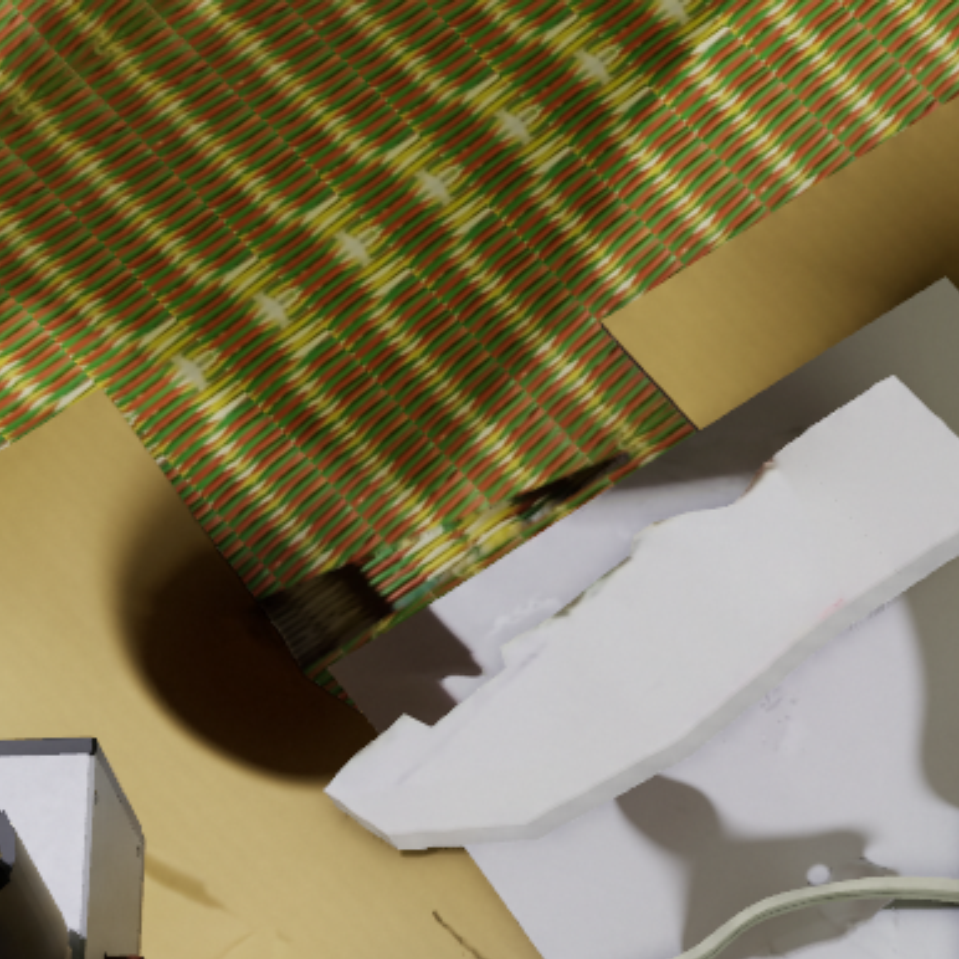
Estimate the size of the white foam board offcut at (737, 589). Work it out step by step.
Actual size ≈ 25.1 cm
Opposite edges: (391, 844), (952, 432)
Size in the image = √((952 - 391)² + (844 - 432)²) = 696 px
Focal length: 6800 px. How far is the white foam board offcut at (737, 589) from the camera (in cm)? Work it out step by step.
Distance from the camera = focal length × actual size / size in the image = 6800 × 25.1 / 696 = 245.2 cm
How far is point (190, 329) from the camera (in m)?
2.434
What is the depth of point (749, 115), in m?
2.471
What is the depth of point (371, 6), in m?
2.489
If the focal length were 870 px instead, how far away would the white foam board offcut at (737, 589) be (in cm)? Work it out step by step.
Distance from the camera = focal length × actual size / size in the image = 870 × 25.1 / 696 = 31.4 cm
